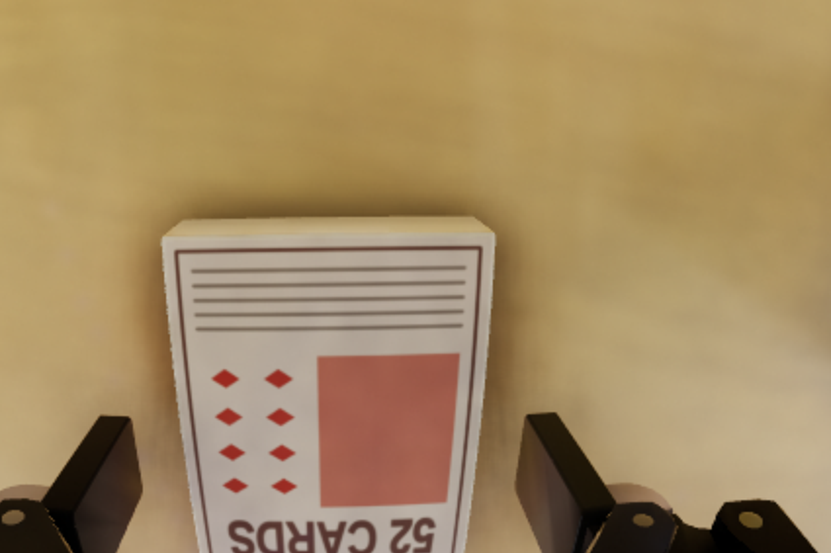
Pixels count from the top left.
> how far do I still have to push forward to be even with the point at 687,241
(Unit: centimeters)
0.5 cm.
> how far do I still have to push forward to be even with the point at 816,79
(Unit: centimeters)
0.5 cm.
> how far do I still have to push forward to be even with the point at 796,383
(Unit: centimeters)
0.6 cm.
> can u tell if the point at 796,383 is left or right of gripper
Right.
> You're trying to reach the point at 687,241. Move left or right?
Right.
> Is the point at 816,79 sitting left or right of the fingertips?
Right.
> Figure out if the end effector must move up or down in its own image frame to point at the point at 816,79.
Up.
